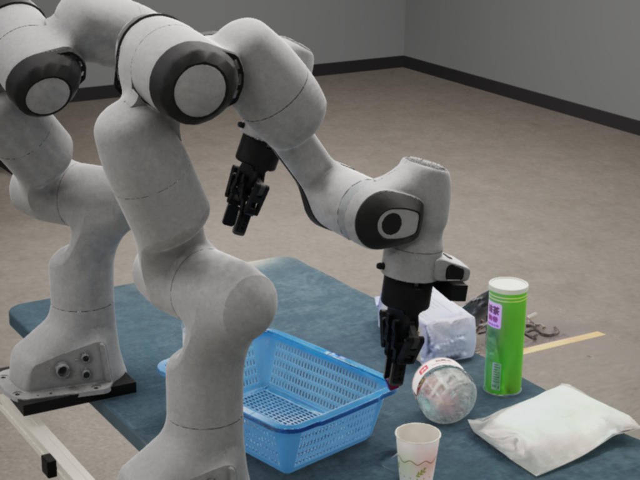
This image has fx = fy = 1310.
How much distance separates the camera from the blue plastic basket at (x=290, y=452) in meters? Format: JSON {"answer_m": 2.00}
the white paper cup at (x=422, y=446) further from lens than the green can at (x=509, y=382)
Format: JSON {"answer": false}
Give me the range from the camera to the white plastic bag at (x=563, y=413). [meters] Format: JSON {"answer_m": 2.15}
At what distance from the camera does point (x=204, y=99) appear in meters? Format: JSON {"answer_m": 1.59}
